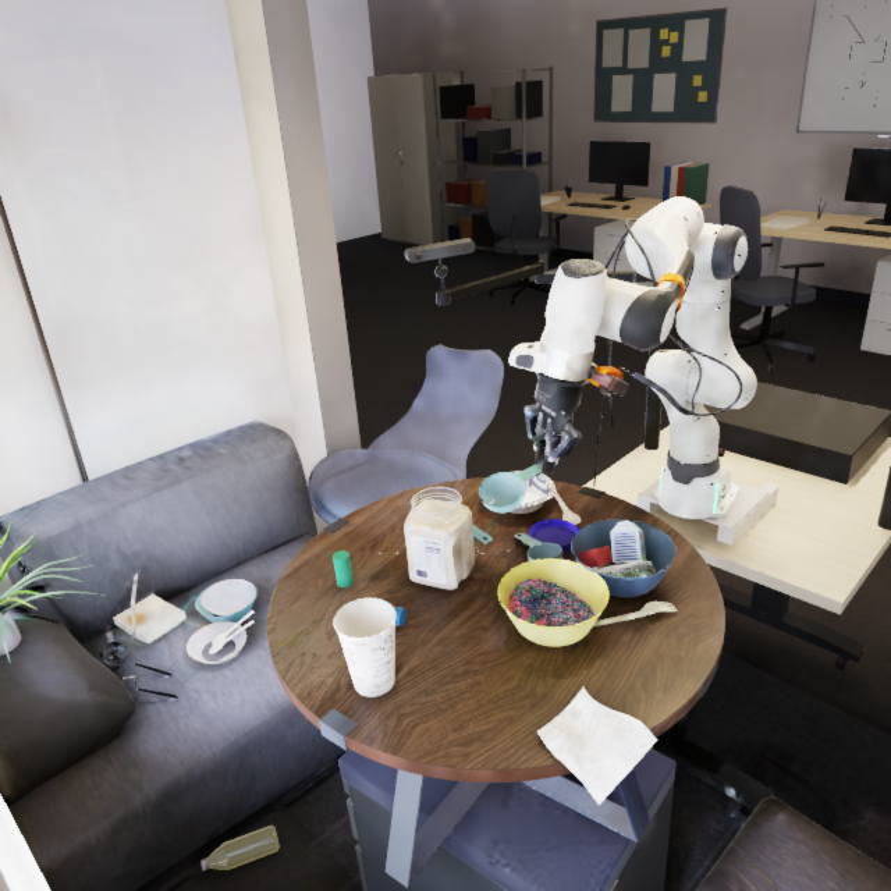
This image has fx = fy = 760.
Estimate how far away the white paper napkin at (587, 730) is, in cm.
99.4
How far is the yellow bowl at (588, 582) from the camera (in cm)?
118.2
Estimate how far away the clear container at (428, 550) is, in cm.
133.2
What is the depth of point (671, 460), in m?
1.812
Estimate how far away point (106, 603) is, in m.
2.283
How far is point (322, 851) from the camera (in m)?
2.068
